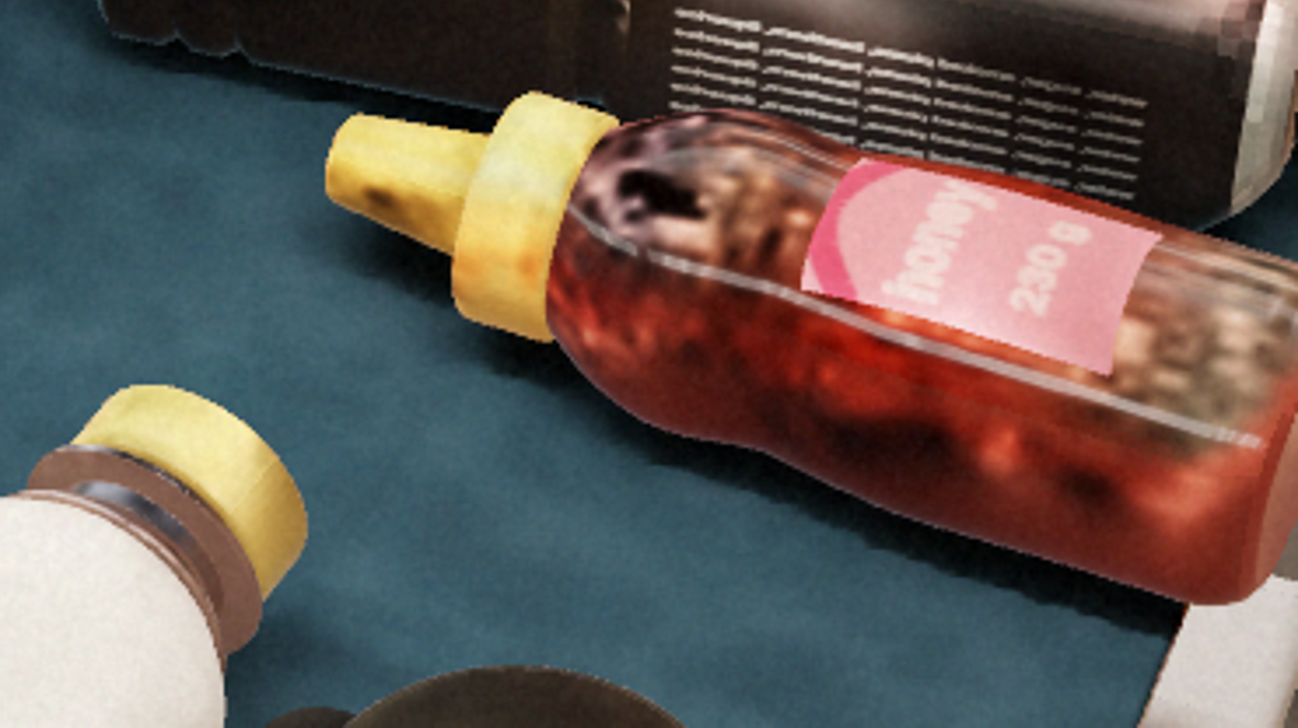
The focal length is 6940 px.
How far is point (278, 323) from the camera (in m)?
1.165
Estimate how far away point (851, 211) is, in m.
1.123
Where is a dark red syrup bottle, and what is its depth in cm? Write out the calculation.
Pixel: (802, 267)
Opposite edges: (886, 510), (989, 171)
Size in pixels = sqrt((989 - 886)^2 + (510 - 171)^2) = 354 px
True size ≈ 5.8 cm
Distance from the camera = focal length * true size / size in pixels = 6940 * 5.8 / 354 = 113.7 cm
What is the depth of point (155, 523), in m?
1.072
